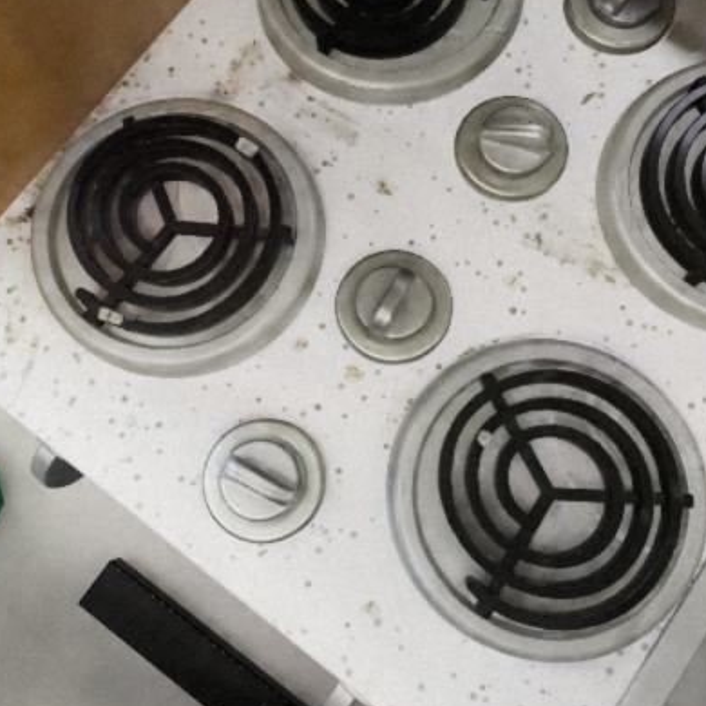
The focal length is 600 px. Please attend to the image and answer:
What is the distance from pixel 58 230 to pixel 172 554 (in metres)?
0.635

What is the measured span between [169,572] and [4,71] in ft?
2.307

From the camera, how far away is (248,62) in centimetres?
30.4

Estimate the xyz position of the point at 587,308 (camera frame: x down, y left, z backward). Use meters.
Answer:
(-0.020, -0.107, -0.269)

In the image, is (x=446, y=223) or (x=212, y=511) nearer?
(x=212, y=511)

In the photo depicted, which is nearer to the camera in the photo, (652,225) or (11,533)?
(652,225)

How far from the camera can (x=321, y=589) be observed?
257mm

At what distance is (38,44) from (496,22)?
0.204 meters

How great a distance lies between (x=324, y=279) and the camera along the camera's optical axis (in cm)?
28.1

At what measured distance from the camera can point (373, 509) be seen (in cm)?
26.1

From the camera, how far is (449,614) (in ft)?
0.789

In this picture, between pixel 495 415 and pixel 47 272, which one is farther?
pixel 47 272

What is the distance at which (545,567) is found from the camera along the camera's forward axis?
0.234 m

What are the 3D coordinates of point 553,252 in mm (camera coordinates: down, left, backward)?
(-47, -93, -275)

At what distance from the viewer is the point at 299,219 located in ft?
0.900

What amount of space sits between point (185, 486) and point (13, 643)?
73.7 centimetres

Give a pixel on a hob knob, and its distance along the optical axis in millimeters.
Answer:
[400,299], 256 millimeters

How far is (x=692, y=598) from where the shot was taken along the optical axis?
0.794ft
